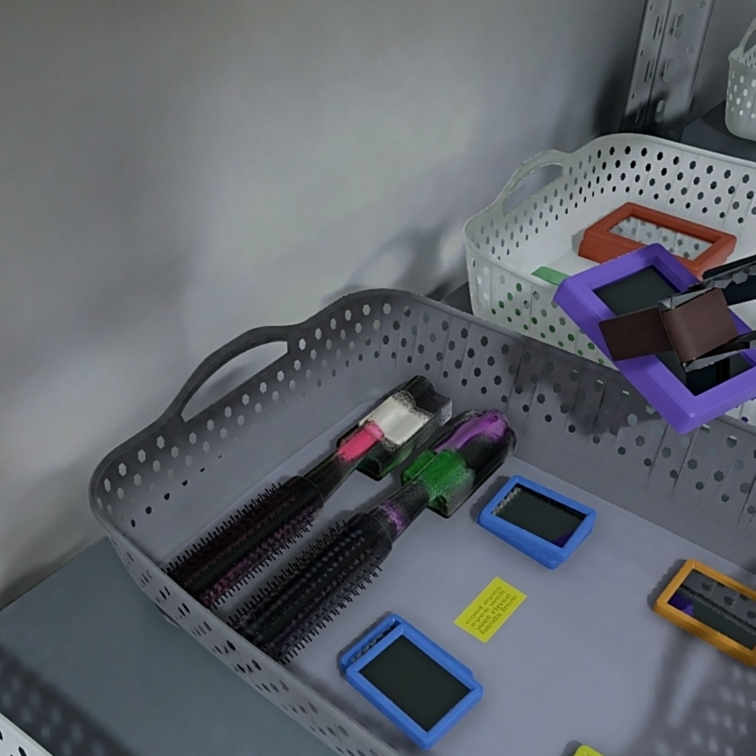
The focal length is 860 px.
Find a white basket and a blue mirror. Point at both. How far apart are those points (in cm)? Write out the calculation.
White basket: at (516, 265), depth ≈ 69.4 cm
Blue mirror: at (559, 535), depth ≈ 47.2 cm
Offset across the image ≈ 18.8 cm
Depth offset = 69.4 − 47.2 = 22.2 cm
Total distance = √(offset across the image² + depth offset²) = √(18.8² + 22.2²) = 29.1 cm
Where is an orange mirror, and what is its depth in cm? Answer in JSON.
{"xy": [701, 591], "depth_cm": 44.8}
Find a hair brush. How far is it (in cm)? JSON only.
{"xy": [339, 563], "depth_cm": 44.5}
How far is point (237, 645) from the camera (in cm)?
35.6
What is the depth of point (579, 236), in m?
0.75
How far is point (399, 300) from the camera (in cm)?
55.7
